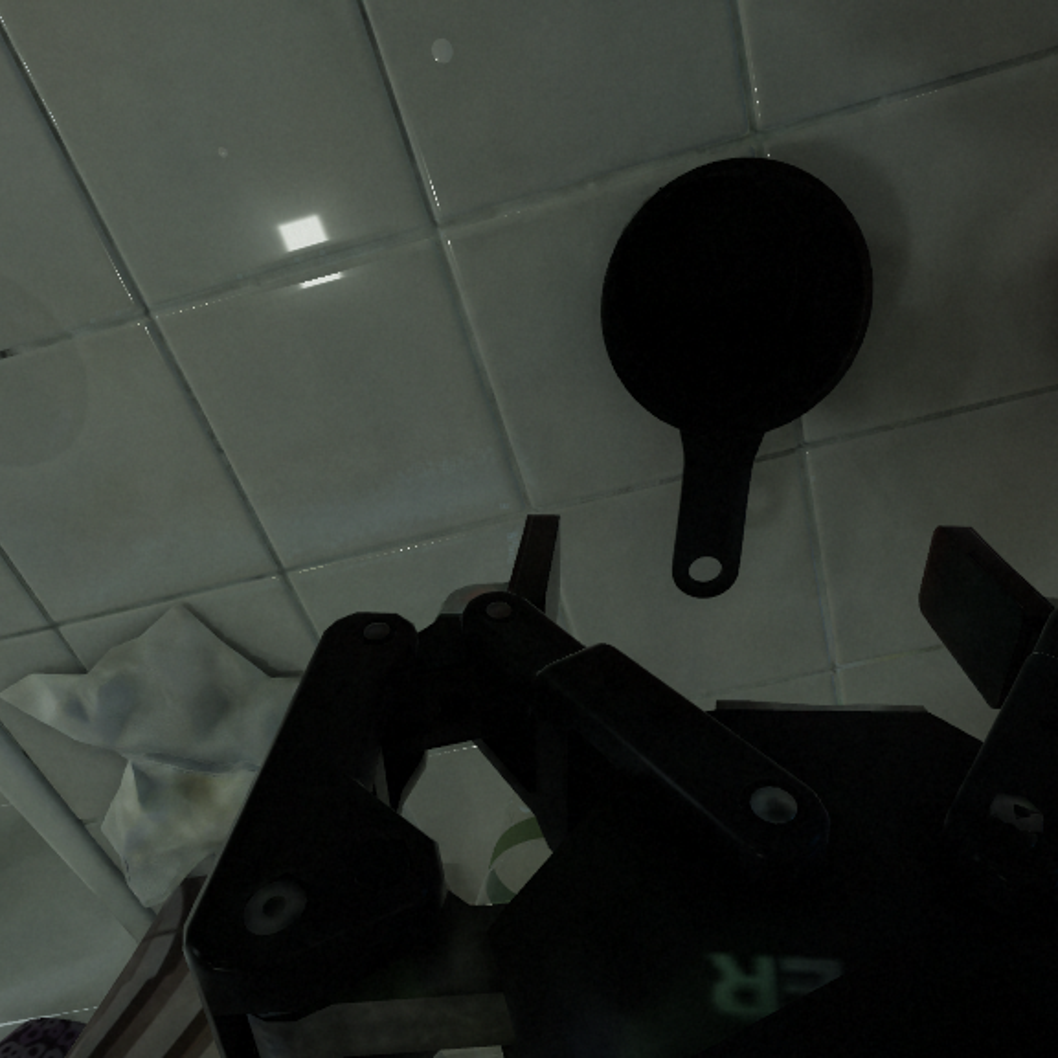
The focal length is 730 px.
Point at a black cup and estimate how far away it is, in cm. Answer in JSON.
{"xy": [754, 274], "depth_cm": 25.9}
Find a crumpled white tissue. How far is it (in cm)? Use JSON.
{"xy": [206, 704], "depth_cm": 33.2}
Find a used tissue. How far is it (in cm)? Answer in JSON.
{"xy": [175, 803], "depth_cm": 34.3}
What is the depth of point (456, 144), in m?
0.243
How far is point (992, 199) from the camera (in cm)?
25.0
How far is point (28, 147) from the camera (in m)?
0.243
